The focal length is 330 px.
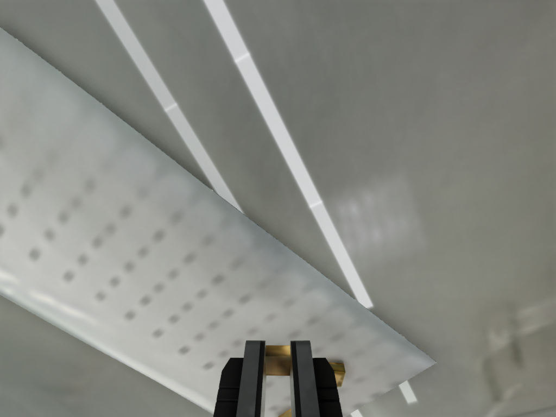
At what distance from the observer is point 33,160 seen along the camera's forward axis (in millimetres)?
111

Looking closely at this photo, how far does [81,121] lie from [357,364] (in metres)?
0.151

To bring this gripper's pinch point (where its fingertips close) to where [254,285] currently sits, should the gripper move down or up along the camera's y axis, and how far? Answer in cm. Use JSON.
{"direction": "up", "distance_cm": 2.5}

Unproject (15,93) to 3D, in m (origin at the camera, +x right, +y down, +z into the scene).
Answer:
(-0.082, -0.036, 0.102)

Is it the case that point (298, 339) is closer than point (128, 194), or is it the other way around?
point (128, 194)

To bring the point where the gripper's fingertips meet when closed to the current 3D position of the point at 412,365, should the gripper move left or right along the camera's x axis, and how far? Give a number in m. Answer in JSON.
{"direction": "right", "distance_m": 0.063}

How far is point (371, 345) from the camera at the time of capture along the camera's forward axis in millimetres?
148

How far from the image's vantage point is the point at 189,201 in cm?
11.7

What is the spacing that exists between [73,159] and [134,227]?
1.21 inches

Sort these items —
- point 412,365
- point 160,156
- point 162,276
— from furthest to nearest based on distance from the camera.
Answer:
point 412,365, point 162,276, point 160,156

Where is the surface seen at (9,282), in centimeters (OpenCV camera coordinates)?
(-11.1, 3.0, 13.5)

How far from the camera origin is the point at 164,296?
0.137 m

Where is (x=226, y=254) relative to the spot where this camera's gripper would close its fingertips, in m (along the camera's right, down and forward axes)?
(-0.020, -0.039, 0.015)

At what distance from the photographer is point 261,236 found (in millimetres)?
123

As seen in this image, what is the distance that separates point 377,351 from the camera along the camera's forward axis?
149 mm

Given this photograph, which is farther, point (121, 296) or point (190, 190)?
point (121, 296)

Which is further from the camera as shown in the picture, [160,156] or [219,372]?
[219,372]

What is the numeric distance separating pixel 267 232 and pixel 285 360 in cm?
4.5

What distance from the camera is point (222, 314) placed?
141mm

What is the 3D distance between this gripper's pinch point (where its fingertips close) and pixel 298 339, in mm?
36

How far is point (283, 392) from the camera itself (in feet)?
0.535

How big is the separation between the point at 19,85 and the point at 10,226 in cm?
5.4

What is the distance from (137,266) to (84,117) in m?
0.059

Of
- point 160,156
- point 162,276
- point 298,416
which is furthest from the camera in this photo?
point 162,276

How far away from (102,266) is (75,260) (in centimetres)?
1.1

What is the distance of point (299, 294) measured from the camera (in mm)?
135

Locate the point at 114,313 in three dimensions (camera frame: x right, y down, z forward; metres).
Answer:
(-0.071, 0.046, 0.141)
